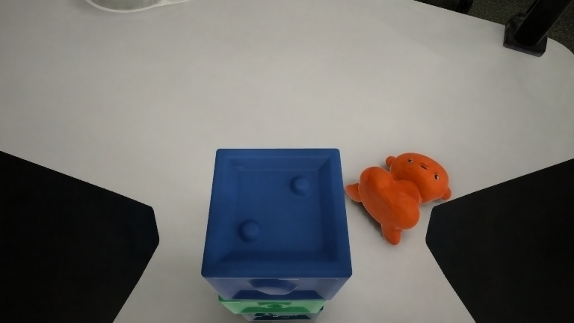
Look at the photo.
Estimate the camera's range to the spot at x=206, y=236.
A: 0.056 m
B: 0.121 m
B: 0.121 m
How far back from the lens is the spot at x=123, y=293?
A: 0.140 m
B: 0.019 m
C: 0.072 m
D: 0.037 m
C: 0.072 m
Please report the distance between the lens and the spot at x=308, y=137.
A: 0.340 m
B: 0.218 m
A: 0.340 m
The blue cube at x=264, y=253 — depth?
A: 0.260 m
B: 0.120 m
B: 0.120 m
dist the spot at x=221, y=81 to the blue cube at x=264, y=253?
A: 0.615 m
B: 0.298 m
B: 0.298 m
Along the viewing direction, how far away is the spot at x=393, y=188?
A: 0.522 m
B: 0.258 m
B: 0.258 m
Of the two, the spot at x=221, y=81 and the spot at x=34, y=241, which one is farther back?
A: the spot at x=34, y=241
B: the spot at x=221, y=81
B: the spot at x=221, y=81
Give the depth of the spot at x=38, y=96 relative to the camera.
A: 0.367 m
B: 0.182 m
A: 0.367 m
